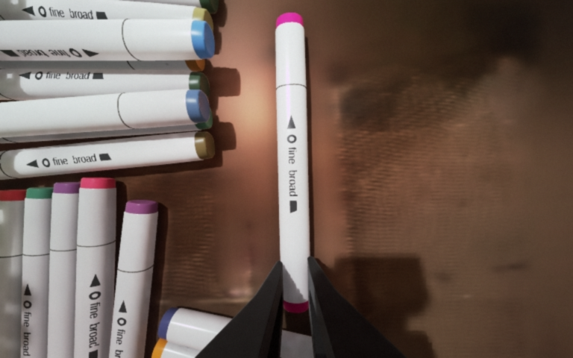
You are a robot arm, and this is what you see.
If you measured straight from the pink cap marker at (290, 160) to the surface at (53, 221) with a ruler, what would you get? Use a full sentence.
The Euclidean distance from the pink cap marker at (290, 160) to the surface at (53, 221) measures 13.2 cm.
Depth reading at the pink cap marker at (290, 160)? Use a full sentence.
Seen from the camera, the pink cap marker at (290, 160) lies at a depth of 9.8 cm.
Quick check: how far is the surface at (116, 27) from the surface at (54, 89)? Reply in plain English.
Straight-line distance, the surface at (116, 27) to the surface at (54, 89): 5.6 cm.
What is the depth value of the surface at (157, 89)? Use a full sentence.
Along the camera's viewing axis, the surface at (157, 89) is 10.2 cm out.
Is the surface at (116, 27) nearer to the camera than the surface at (39, 236), or the other way round? Use a full sentence.
Between the surface at (39, 236) and the surface at (116, 27), the one that comes first in depth is the surface at (116, 27).
